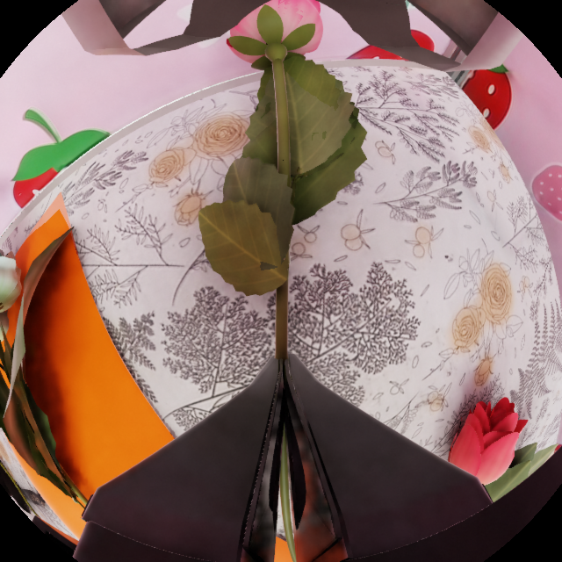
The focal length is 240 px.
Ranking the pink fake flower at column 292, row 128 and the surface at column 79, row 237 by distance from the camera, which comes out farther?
the surface at column 79, row 237

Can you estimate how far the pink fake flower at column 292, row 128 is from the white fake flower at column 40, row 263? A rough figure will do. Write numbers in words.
seventeen centimetres

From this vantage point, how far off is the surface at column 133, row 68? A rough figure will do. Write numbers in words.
eleven centimetres

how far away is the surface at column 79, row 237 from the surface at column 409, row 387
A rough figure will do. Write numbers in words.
twenty-four centimetres

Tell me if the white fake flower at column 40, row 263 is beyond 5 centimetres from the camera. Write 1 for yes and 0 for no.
1

